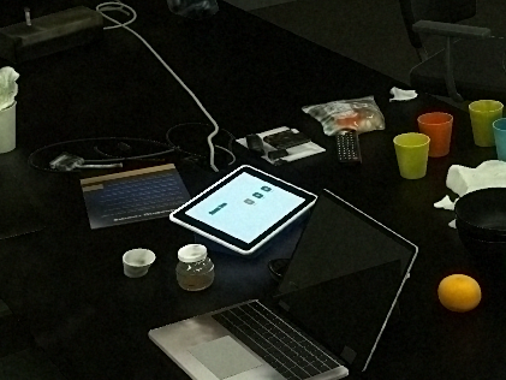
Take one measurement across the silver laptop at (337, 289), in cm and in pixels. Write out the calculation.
True size ≈ 22.3 cm
Opposite edges: (318, 335), (370, 217)
Size in the image = √((370 − 318)² + (335 − 217)²) = 129 px
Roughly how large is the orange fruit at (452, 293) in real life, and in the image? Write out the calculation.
True size ≈ 7.3 cm
Opposite edges: (438, 293), (480, 293)
Size in the image = 480 − 438 = 42 px
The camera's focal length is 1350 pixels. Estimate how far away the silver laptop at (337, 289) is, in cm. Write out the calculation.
Distance from the camera = focal length × true size / size in the image = 1350 × 22.3 / 129 = 233.4 cm
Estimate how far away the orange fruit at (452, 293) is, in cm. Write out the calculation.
Distance from the camera = focal length × true size / size in the image = 1350 × 7.3 / 42 = 234.6 cm
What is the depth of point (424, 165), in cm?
292.3
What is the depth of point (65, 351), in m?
2.323
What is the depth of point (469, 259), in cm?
256.6
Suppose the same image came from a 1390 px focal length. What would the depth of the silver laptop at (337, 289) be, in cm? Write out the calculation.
Distance from the camera = focal length × true size / size in the image = 1390 × 22.3 / 129 = 240.3 cm
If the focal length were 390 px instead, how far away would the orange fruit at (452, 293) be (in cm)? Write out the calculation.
Distance from the camera = focal length × true size / size in the image = 390 × 7.3 / 42 = 67.8 cm
